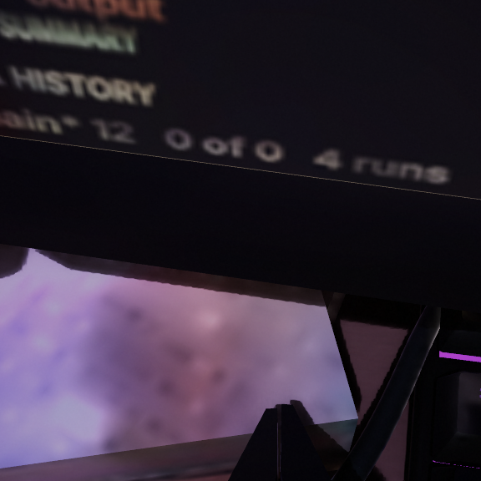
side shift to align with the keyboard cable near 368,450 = Right: 0.016 m
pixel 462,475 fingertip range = 0.045 m
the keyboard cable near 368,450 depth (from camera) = 0.142 m
